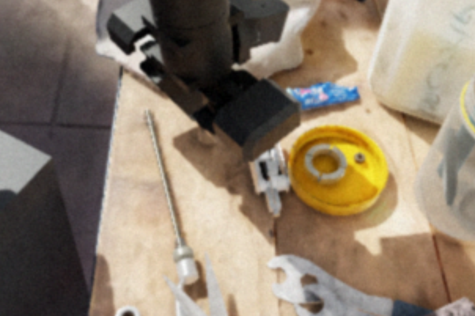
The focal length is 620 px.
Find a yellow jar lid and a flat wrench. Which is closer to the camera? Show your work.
Yellow jar lid: pixel (345, 197), depth ≈ 56.4 cm
Flat wrench: pixel (368, 302), depth ≈ 50.3 cm
Comparison: 50.3 < 56.4
Answer: flat wrench
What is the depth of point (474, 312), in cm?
47.4
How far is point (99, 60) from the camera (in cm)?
190.9
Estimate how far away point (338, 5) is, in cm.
73.4
